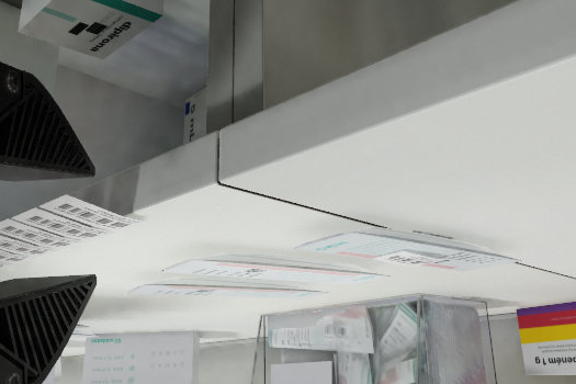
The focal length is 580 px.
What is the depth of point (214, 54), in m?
0.219
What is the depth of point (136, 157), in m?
0.871
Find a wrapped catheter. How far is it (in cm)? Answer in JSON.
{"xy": [485, 257], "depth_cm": 28.7}
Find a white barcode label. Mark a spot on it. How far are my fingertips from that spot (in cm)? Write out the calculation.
Where the fingertips would meet: at (55, 227), depth ≈ 18.8 cm
White barcode label: at (407, 258), depth ≈ 27.1 cm
Forward = object depth - fingertip depth = 27.1 - 18.8 = 8.3 cm
Right of the fingertips ≈ 12.5 cm
Down from the fingertips ≈ 2.4 cm
Straight-line distance = √(forward² + right² + down²) = √(8.3² + 12.5² + 2.4²) = 15.2 cm
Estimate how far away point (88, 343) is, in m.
0.737
